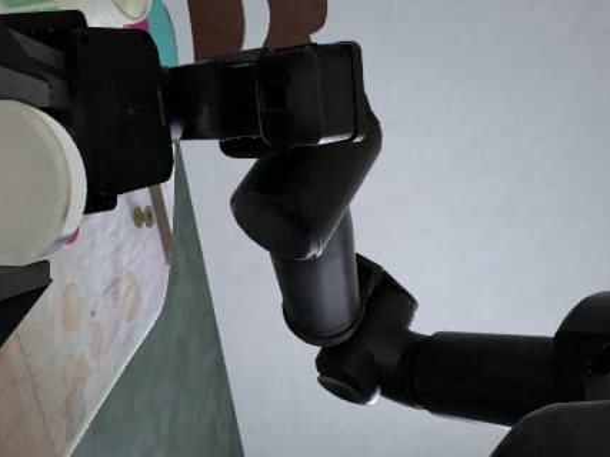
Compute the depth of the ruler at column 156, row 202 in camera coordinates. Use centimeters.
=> Roughly 58.0 centimetres.
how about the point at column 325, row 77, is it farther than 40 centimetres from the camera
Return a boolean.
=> False
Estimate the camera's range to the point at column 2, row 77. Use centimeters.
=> Roughly 12.8 centimetres.
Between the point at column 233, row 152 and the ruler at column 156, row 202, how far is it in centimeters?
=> Roughly 20.6 centimetres.
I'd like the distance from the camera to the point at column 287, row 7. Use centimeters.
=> Roughly 92.0 centimetres.
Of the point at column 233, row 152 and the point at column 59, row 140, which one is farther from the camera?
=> The point at column 233, row 152.
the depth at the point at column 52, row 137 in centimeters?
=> Roughly 13.8 centimetres.
